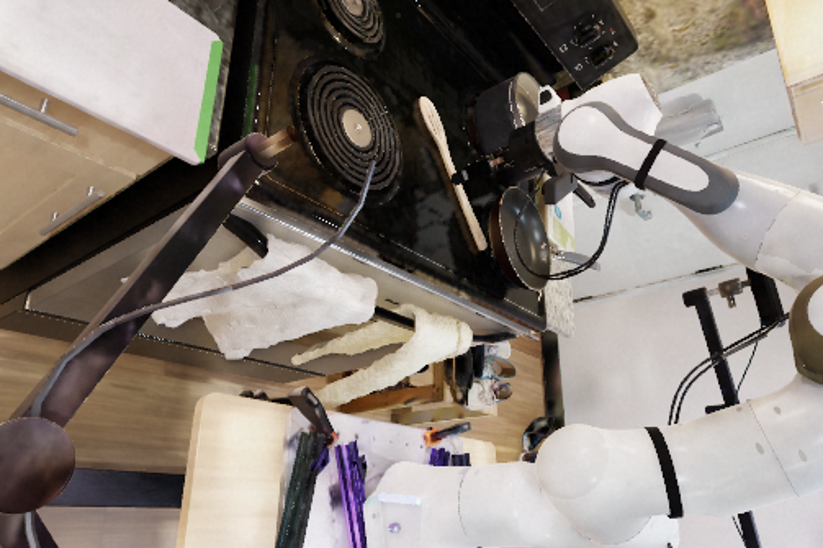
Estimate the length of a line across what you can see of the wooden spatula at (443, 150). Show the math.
Real span ~ 29.6 cm
Edges: (423, 96), (481, 250)
Span in the image = sqrt((481 - 423)**2 + (250 - 96)**2) = 165 px
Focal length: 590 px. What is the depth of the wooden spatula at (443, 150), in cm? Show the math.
Distance from the camera = focal length * real span / span in the image = 590 * 29.6 / 165 = 105.8 cm
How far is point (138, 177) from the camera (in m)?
0.88
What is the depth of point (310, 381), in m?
1.90
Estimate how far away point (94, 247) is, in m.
0.96
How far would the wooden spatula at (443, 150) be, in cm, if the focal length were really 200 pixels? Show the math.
Distance from the camera = focal length * real span / span in the image = 200 * 29.6 / 165 = 35.9 cm
